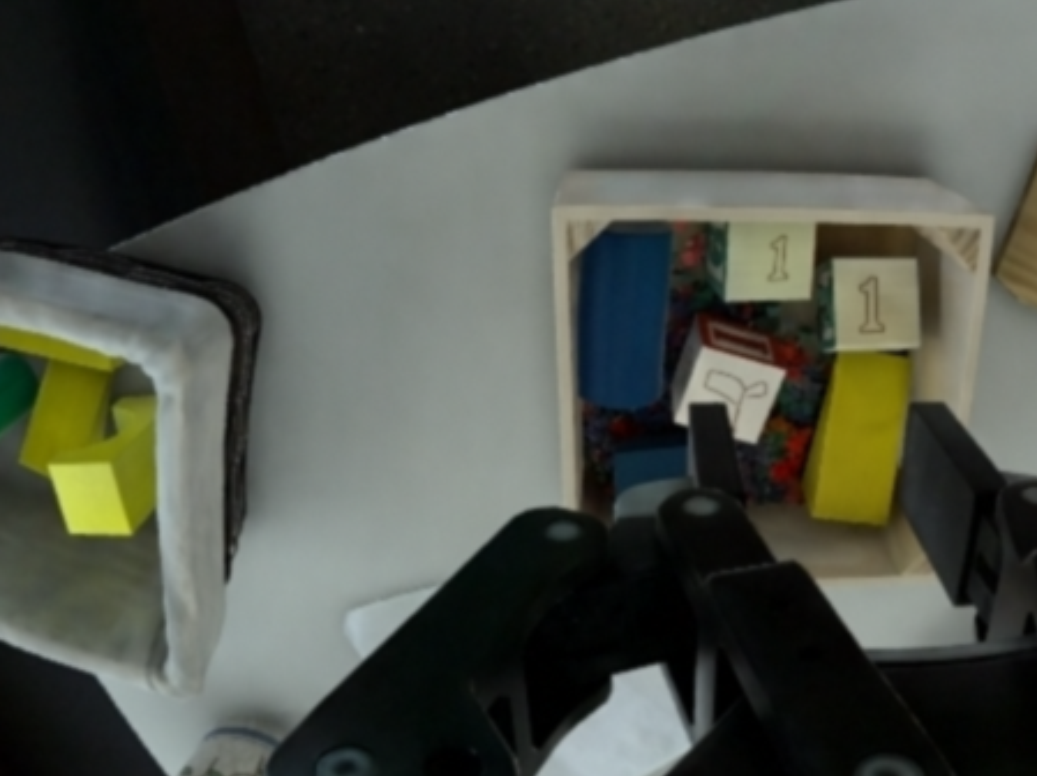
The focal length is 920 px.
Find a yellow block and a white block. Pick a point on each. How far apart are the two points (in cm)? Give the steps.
Yellow block: pixel (864, 469), depth ≈ 33.1 cm
White block: pixel (733, 368), depth ≈ 30.1 cm
Difference in the image plane ≈ 6.3 cm
Depth difference = 33.1 − 30.1 = 3.0 cm
Straight-line distance = √(difference in the image plane² + depth difference²) = √(6.3² + 3.0²) = 7.0 cm
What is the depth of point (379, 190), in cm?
31.5
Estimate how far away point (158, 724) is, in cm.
41.6
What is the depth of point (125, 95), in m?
0.559
